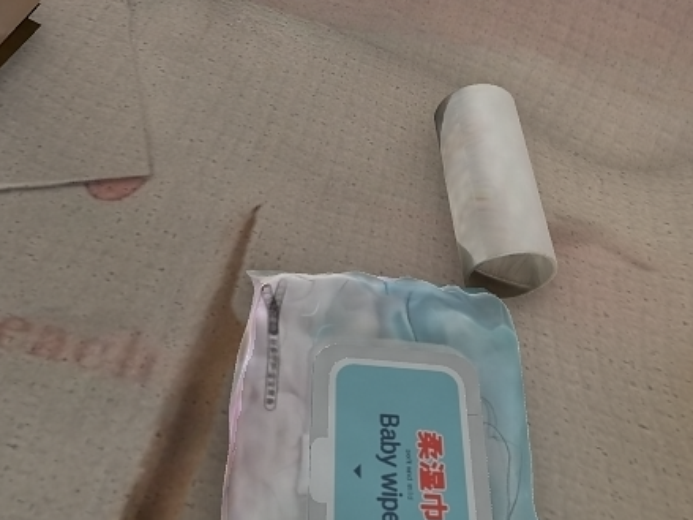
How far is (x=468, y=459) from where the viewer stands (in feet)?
0.876

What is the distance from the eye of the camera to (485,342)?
296 millimetres

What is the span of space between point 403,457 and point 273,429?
0.046 meters

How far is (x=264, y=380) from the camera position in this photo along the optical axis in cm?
27.0

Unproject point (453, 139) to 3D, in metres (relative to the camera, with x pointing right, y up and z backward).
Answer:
(0.052, 0.058, -0.364)

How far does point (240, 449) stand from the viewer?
258 mm

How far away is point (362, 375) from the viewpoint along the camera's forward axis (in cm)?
27.6

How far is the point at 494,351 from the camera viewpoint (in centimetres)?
29.5

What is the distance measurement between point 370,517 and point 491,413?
0.062 meters

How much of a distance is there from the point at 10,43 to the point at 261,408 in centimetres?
23.3

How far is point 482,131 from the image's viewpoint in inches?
14.04

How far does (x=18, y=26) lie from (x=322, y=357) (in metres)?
0.228

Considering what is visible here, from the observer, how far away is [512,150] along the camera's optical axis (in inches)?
13.86

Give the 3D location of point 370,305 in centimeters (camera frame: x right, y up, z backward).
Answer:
(0.9, -1.7, -29.0)

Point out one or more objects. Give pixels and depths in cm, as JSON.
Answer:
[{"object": "white paper roll", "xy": [502, 169], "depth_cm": 34.4}]
